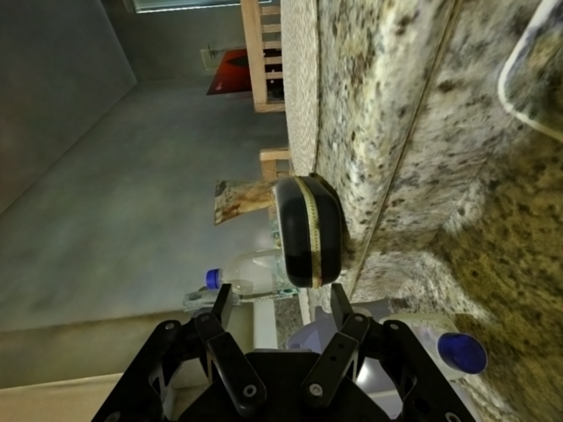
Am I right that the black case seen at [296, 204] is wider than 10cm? no
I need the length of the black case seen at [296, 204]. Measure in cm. It comes to about 12.9cm.
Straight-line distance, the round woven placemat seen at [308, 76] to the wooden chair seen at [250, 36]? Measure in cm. ~66.2cm
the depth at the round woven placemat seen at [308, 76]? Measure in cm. Approximately 27.3cm.
